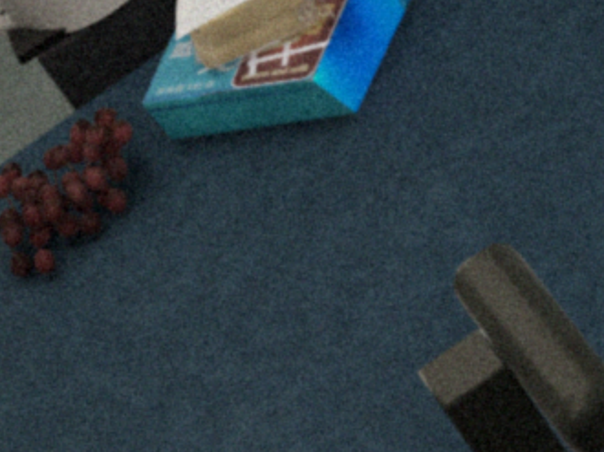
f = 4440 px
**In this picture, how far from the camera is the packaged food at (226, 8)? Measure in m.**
3.46 m

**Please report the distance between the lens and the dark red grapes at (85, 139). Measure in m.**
3.50 m

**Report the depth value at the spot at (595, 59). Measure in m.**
3.35 m

